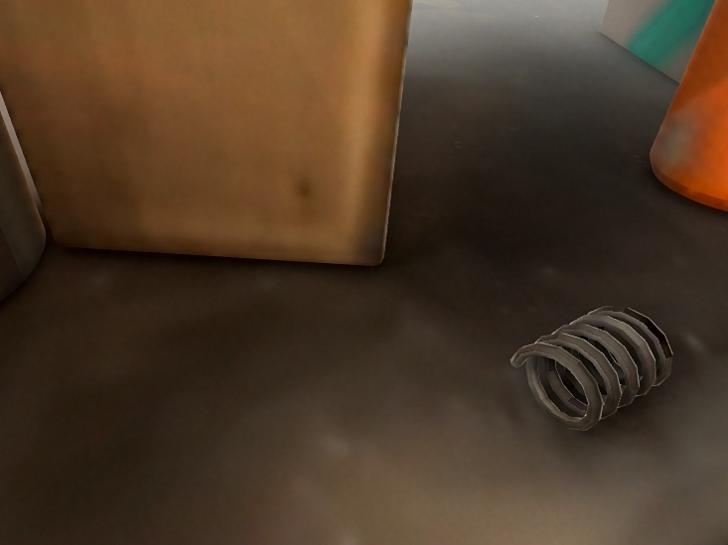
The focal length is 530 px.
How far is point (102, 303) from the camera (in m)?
0.148
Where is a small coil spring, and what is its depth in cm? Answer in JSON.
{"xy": [635, 385], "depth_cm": 11.1}
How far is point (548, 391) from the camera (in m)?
0.129
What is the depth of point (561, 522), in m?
0.103
